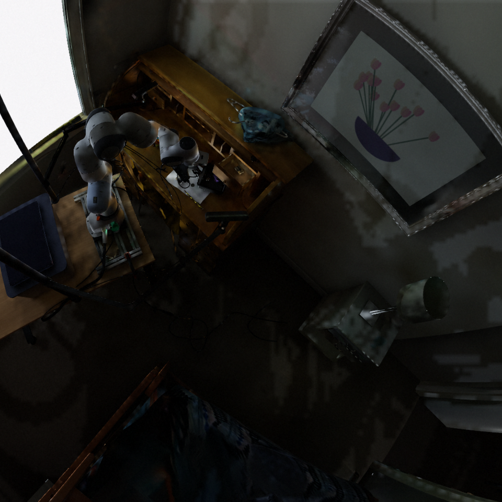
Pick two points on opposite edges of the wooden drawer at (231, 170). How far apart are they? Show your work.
Physical span ≈ 20.0 cm
Edges: (221, 161), (247, 186)
Span in the image = √((247 - 221)² + (186 - 161)²) = 36 px
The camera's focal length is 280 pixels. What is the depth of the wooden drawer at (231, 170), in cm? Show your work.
Distance = focal length · physical span / span in the image = 280 · 20.0 / 36 = 155.6 cm
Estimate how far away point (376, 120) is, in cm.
108.1
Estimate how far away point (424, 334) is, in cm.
195.0
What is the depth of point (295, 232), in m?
2.140
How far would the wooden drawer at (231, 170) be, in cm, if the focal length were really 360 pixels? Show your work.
Distance = focal length · physical span / span in the image = 360 · 20.0 / 36 = 200.0 cm
